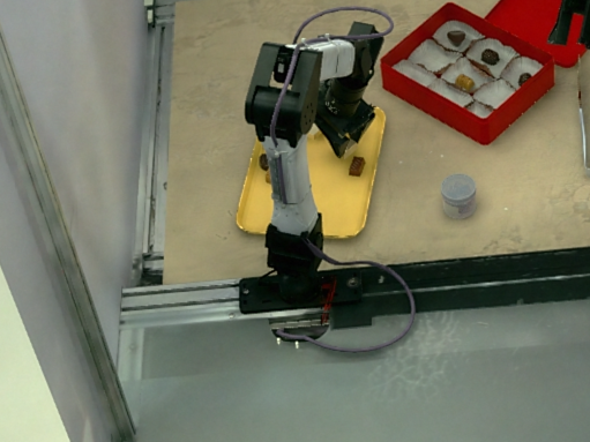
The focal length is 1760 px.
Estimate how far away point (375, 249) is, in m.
2.91
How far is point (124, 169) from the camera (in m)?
3.02
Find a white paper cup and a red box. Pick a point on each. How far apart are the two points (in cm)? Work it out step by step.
White paper cup: pixel (430, 53), depth ~ 319.8 cm
Red box: pixel (448, 114), depth ~ 305.2 cm
Difference across the image ~ 12.0 cm
Depth difference = 319.8 - 305.2 = 14.6 cm
Distance = sqrt(difference across the image**2 + depth difference**2) = sqrt(12.0**2 + 14.6**2) = 18.9 cm
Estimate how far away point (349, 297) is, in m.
2.83
